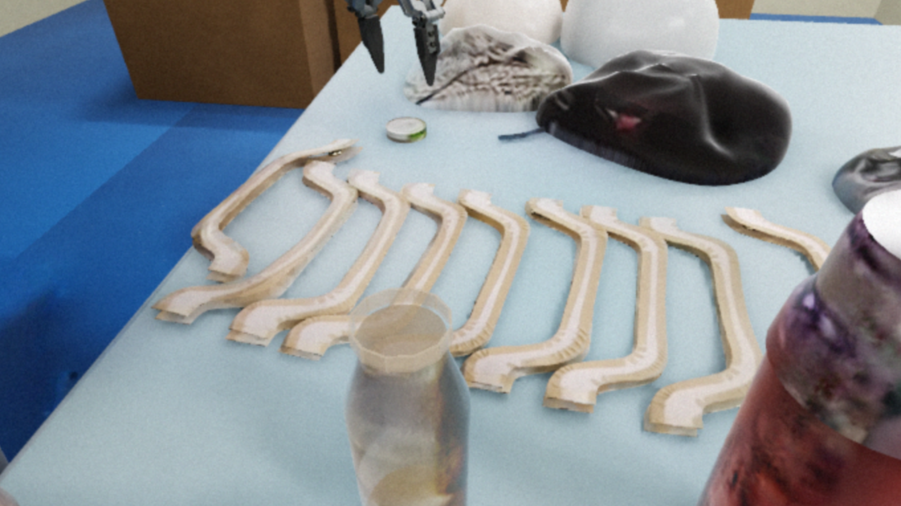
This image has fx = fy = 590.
In the camera picture, the vertical way to aim at the surface at (432, 282) is up.
Projected onto the approach axis, the distance from the fingertips to the translucent bottle located at (402, 427) comes to 3 inches.
The remaining forward travel before the fingers are even with the surface at (432, 282) is 13 inches.
